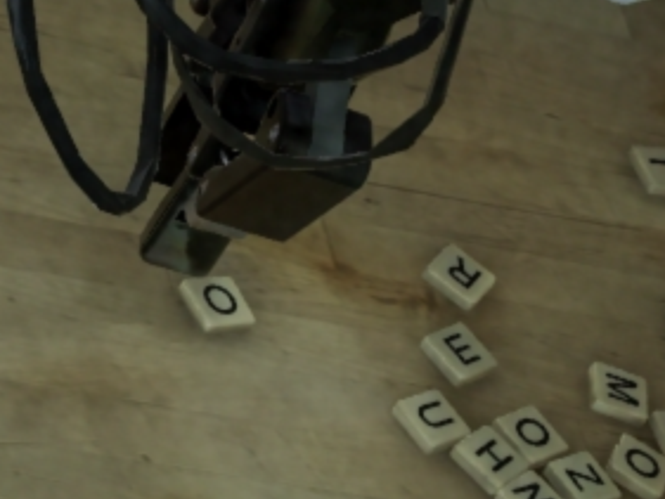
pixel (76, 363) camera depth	4.3 ft
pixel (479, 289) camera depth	4.7 ft
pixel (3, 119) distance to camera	4.5 ft
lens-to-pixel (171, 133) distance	4.3 ft
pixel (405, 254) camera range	4.7 ft
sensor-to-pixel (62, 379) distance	4.3 ft
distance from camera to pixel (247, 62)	3.5 ft
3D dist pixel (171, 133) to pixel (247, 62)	0.7 ft
